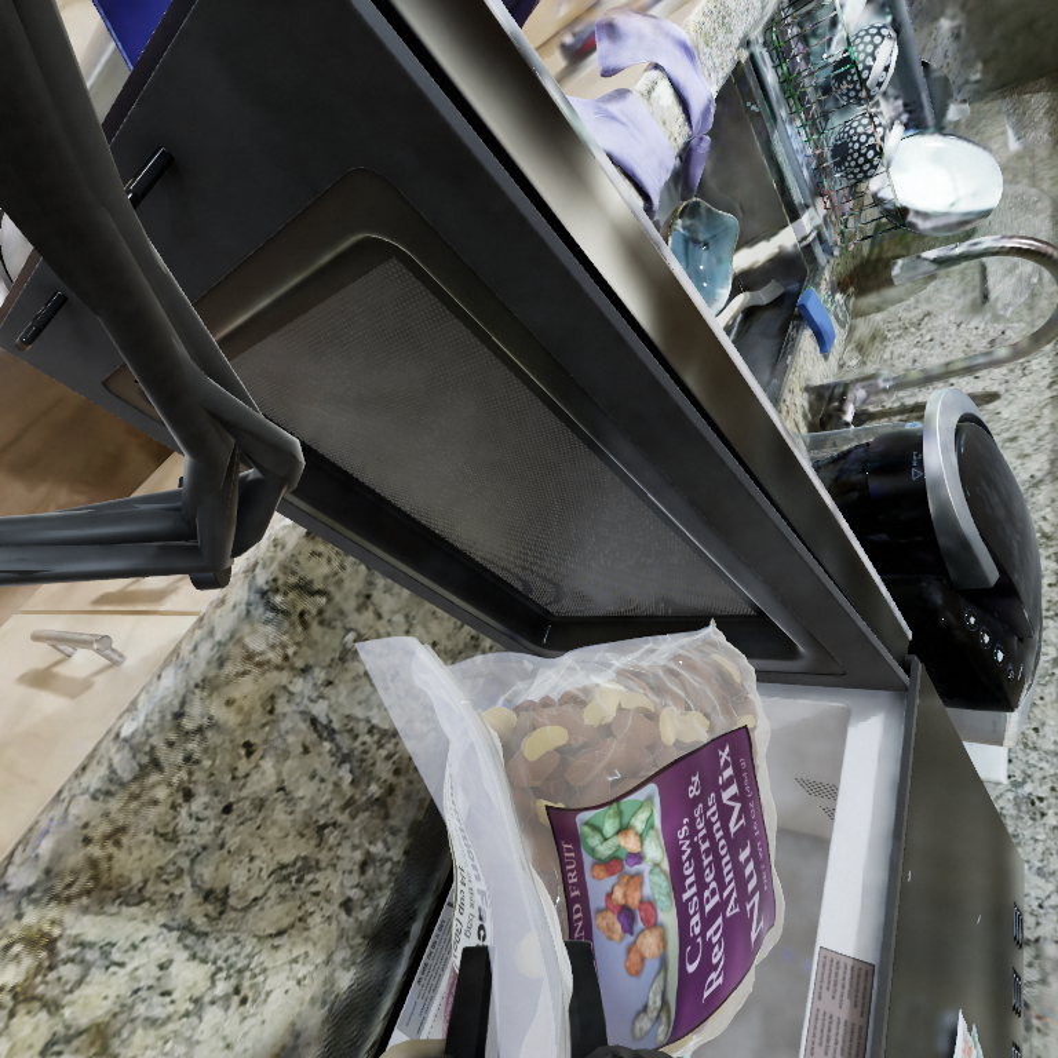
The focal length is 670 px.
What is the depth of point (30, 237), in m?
0.059
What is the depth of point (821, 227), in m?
1.156
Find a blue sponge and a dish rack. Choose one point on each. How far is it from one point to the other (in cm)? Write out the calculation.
Blue sponge: pixel (827, 335), depth ≈ 112.9 cm
Dish rack: pixel (773, 54), depth ≈ 108.3 cm
Gap across the image ≈ 45.7 cm
Depth gap = 112.9 − 108.3 = 4.6 cm
Straight-line distance = √(gap across the image² + depth gap²) = √(45.7² + 4.6²) = 45.9 cm
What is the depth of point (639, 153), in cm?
73.7
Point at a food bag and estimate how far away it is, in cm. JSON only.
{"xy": [588, 768], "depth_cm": 16.3}
